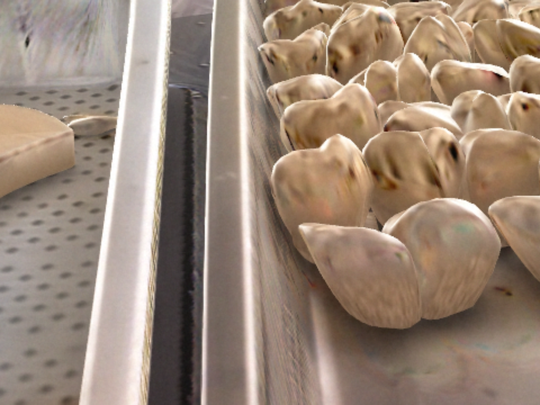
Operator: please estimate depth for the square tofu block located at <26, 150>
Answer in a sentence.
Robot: I'd estimate 516 millimetres.
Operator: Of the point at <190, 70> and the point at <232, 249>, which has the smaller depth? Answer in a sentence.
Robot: The point at <232, 249> is nearer.
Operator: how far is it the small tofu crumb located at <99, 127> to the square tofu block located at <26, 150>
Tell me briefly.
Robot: Best guess: 55 millimetres.
